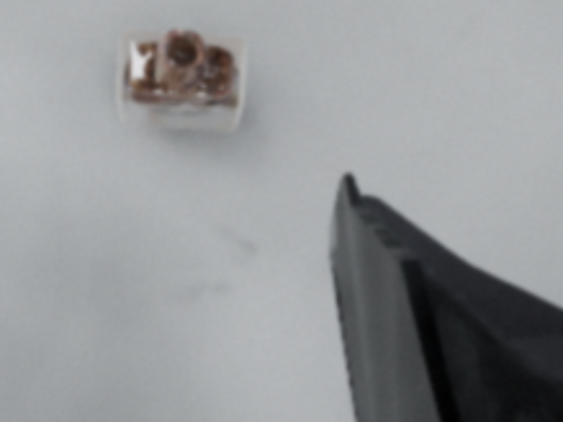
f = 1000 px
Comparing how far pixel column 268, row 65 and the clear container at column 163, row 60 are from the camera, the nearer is the clear container at column 163, row 60.
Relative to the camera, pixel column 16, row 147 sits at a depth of 287 mm.
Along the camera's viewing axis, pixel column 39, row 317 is 281 mm out.
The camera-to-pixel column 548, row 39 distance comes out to 309 mm.
